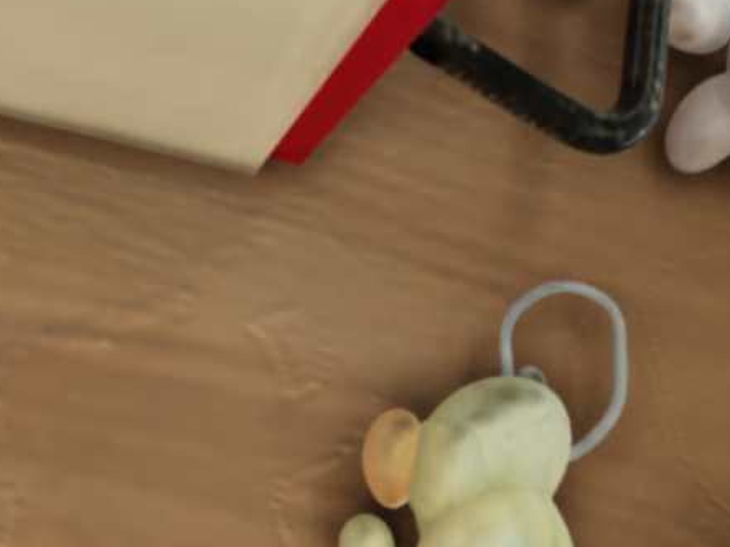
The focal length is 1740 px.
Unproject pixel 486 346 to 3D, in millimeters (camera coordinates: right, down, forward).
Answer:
(25, 15, 363)

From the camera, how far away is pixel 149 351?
339mm

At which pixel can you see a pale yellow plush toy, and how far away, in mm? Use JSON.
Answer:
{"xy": [473, 519], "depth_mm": 321}

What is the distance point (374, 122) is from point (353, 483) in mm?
78

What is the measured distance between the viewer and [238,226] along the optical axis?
35.3cm

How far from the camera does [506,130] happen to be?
1.245ft

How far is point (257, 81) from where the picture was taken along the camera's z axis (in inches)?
12.49

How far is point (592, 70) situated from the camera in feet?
1.284

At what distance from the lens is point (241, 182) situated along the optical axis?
0.356 meters

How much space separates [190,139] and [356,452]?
2.74 inches

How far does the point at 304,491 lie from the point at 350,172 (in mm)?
68

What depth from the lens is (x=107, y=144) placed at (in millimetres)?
349

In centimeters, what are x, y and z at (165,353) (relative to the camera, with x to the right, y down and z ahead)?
(-3.8, 1.5, 34.0)

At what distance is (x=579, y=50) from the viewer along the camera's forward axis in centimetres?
39.2
